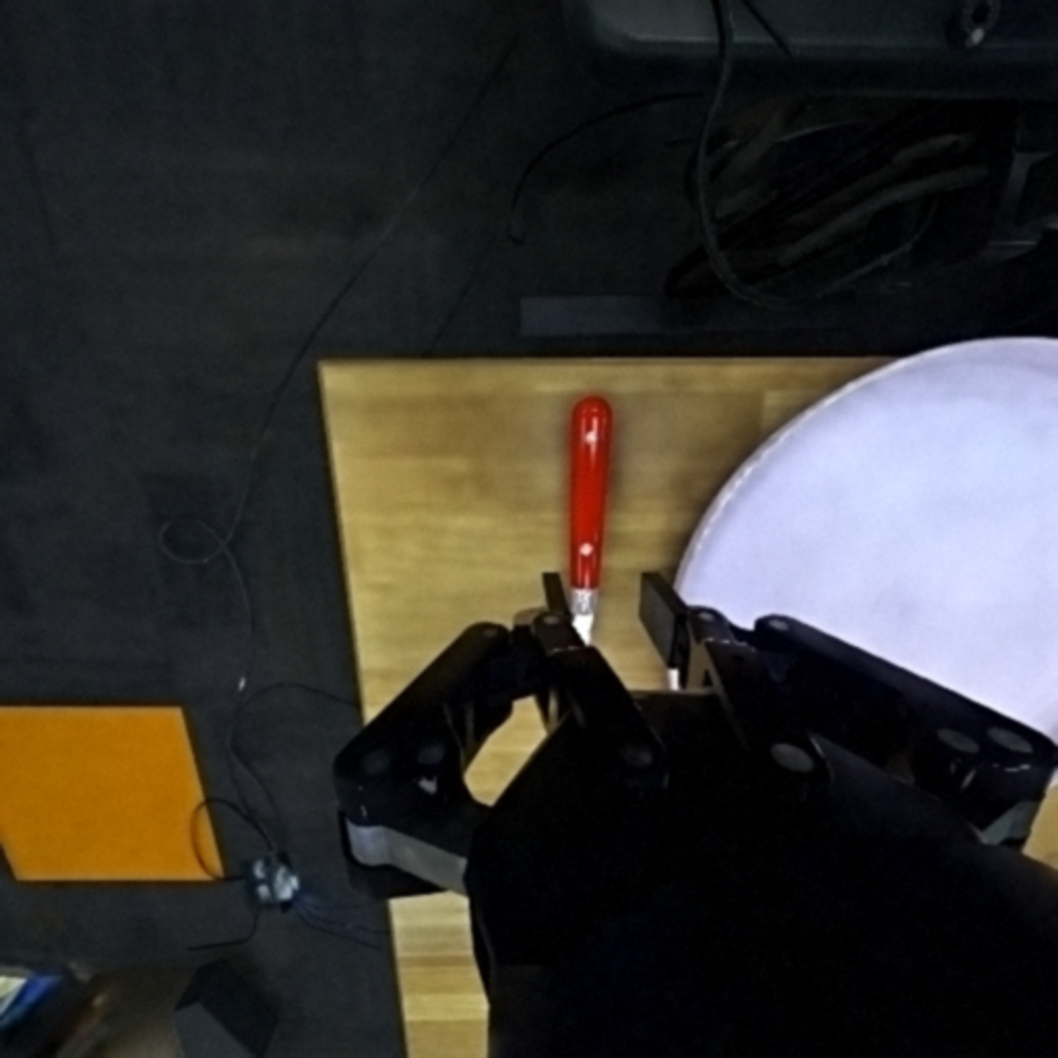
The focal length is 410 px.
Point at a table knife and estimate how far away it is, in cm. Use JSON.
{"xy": [587, 470], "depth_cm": 17.6}
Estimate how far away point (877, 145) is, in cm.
15.5
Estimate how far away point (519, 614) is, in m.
0.139
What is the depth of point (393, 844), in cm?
7.3
